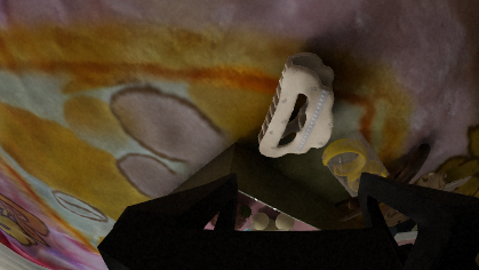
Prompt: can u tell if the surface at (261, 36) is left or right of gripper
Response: left

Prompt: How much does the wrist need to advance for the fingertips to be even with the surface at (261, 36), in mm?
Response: 40 mm.

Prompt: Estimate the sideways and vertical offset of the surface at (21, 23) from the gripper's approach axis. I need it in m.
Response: The gripper should go 0.191 m left and 0.108 m up.

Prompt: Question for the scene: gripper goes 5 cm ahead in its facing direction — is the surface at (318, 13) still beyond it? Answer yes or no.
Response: no

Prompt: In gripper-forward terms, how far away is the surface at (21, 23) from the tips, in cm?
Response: About 1.6 cm along the axis.

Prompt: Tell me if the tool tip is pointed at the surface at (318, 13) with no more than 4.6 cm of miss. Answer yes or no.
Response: no

